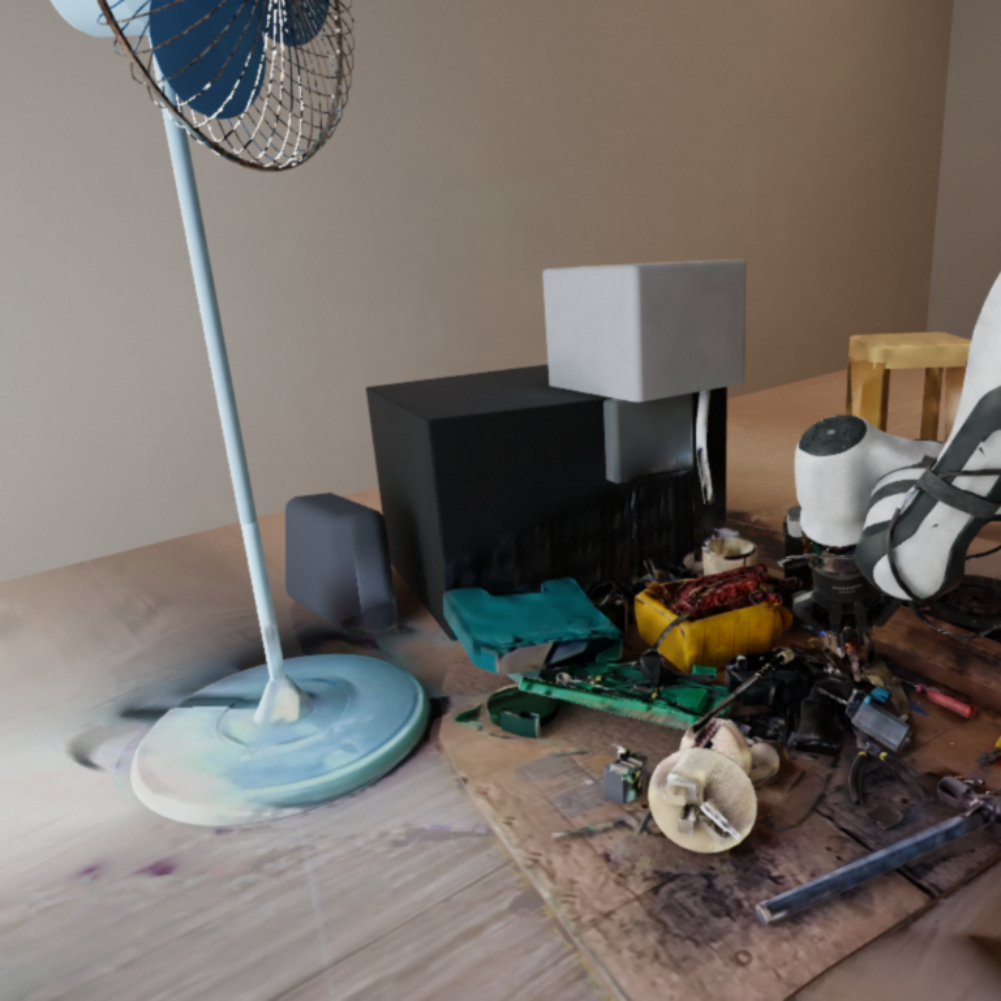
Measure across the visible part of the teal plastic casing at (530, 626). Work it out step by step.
Physical span ≈ 24.7 cm
Opposite edges: (455, 634), (607, 618)
Apparent span = √((607 - 455)² + (634 - 618)²) = 153 px
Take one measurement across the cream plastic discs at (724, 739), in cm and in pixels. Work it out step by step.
Physical span ≈ 11.2 cm
Opposite edges: (700, 719), (770, 777)
Apparent span = √((770 - 700)² + (777 - 719)²) = 91 px
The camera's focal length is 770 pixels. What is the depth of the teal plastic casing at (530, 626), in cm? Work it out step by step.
Distance = focal length · physical span / apparent span = 770 · 24.7 / 153 = 124.3 cm
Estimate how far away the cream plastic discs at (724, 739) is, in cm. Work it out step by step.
Distance = focal length · physical span / apparent span = 770 · 11.2 / 91 = 94.8 cm
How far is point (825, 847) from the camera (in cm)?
86.7
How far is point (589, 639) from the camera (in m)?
1.200
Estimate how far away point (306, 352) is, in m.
2.212
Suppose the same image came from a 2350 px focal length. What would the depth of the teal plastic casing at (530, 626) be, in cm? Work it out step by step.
Distance = focal length · physical span / apparent span = 2350 · 24.7 / 153 = 379.4 cm
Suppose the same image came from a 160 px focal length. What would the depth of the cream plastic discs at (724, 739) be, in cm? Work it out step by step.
Distance = focal length · physical span / apparent span = 160 · 11.2 / 91 = 19.7 cm
